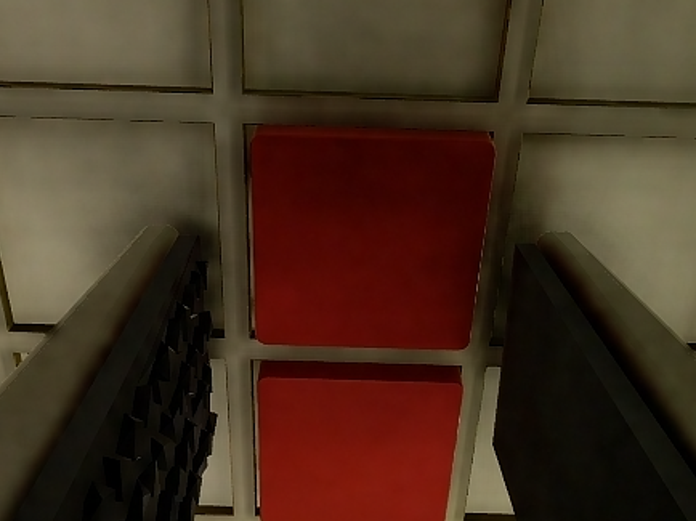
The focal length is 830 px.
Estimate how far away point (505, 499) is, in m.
0.118
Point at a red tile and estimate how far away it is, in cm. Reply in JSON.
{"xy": [366, 239], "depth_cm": 9.0}
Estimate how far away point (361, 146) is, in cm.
8.5
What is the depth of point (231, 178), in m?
0.090
